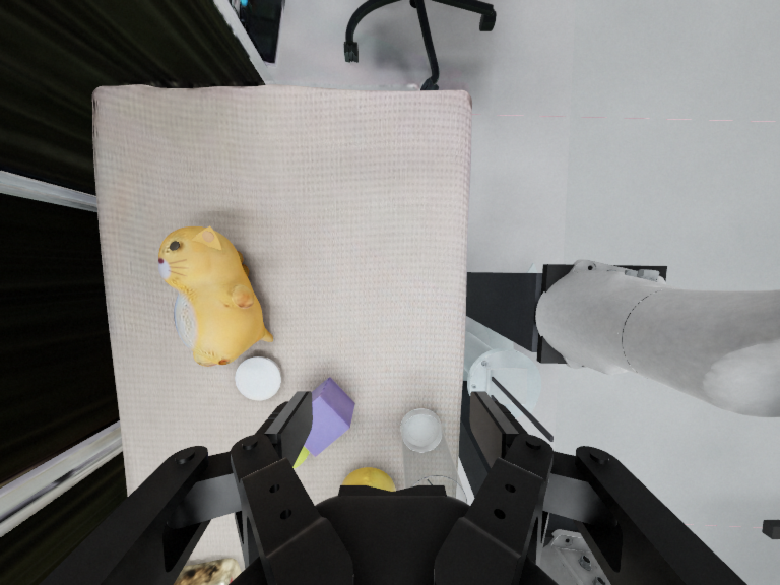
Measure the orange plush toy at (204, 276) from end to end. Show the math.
Physical size ≈ 19.4 cm
Edges: (186, 226), (234, 360)
Apparent size = √((234 - 186)² + (360 - 226)²) = 142 px
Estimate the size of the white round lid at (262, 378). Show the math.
Physical size ≈ 7.8 cm
Edges: (234, 378), (281, 378)
Apparent size = 281 - 234 = 47 px
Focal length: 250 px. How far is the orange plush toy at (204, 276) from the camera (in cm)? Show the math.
Distance from the camera = focal length × physical size / apparent size = 250 × 19.4 / 142 = 34.2 cm
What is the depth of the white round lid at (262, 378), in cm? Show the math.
Distance from the camera = focal length × physical size / apparent size = 250 × 7.8 / 47 = 41.5 cm
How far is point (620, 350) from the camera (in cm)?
29.2
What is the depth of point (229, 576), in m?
0.437
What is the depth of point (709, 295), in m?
0.235
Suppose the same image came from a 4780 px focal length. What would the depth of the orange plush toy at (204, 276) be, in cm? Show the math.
Distance from the camera = focal length × physical size / apparent size = 4780 × 19.4 / 142 = 653.0 cm
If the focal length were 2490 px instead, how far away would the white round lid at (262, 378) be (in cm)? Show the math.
Distance from the camera = focal length × physical size / apparent size = 2490 × 7.8 / 47 = 413.2 cm
